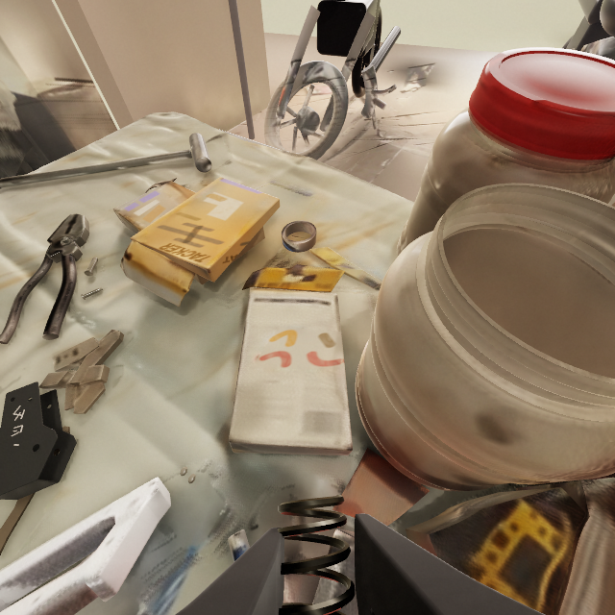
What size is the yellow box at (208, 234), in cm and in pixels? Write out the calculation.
Actual span ≈ 20.9 cm
Endpoints: (137, 284), (267, 194)
Span in the image = √((267 − 137)² + (284 − 194)²) = 158 px
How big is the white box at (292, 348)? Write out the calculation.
Actual span ≈ 20.6 cm
Endpoints: (290, 454), (295, 265)
Span in the image = √((295 − 290)² + (454 − 265)²) = 189 px
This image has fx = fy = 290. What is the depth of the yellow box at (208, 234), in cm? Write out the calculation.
Distance from the camera = focal length × actual span ÷ span in the image = 290 × 20.9 ÷ 158 = 38.4 cm
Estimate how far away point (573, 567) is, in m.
0.164
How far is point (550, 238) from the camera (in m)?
0.177
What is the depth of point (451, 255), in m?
0.232
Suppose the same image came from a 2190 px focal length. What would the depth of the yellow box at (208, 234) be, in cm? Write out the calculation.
Distance from the camera = focal length × actual span ÷ span in the image = 2190 × 20.9 ÷ 158 = 289.7 cm
